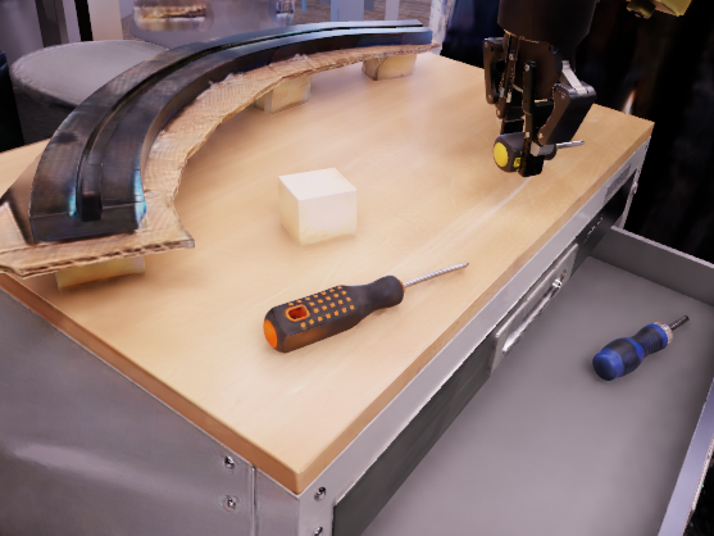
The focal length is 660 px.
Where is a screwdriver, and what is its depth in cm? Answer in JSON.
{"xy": [508, 149], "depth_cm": 57.8}
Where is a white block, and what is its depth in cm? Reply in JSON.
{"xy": [318, 196], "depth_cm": 53.2}
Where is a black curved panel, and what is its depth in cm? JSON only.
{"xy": [148, 142], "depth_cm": 52.4}
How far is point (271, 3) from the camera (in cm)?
180.8
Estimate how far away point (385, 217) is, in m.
0.604
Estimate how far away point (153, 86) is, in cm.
62.8
